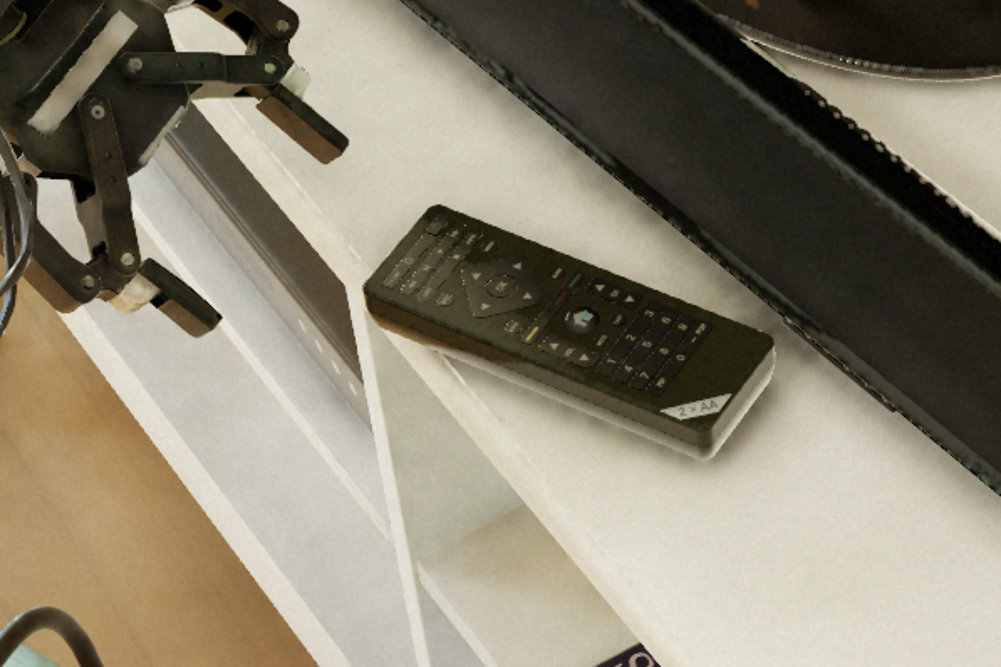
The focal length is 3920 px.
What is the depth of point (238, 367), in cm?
220.2
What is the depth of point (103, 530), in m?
2.314
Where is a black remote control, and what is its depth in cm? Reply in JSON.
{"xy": [487, 275], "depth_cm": 153.8}
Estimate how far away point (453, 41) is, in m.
1.629
